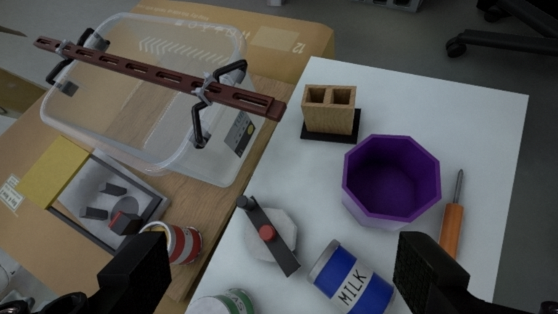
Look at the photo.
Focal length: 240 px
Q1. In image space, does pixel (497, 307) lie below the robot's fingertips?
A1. yes

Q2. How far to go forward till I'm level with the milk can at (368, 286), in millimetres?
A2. 120 mm

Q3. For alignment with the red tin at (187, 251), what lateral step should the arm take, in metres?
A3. left: 0.123 m

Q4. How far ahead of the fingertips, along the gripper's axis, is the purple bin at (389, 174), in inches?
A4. 8.6 in

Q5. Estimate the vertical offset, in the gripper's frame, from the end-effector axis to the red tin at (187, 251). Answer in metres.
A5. down: 0.155 m

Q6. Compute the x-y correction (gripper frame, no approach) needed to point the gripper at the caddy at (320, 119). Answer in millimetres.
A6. right: 53 mm, then up: 17 mm

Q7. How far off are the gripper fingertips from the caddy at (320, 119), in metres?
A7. 0.255 m

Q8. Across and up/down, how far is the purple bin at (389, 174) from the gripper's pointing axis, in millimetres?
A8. right: 136 mm, then down: 48 mm

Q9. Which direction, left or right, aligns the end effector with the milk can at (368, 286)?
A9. right

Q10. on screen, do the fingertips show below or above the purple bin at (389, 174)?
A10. below

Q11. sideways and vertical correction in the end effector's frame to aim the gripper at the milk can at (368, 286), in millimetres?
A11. right: 82 mm, then down: 123 mm

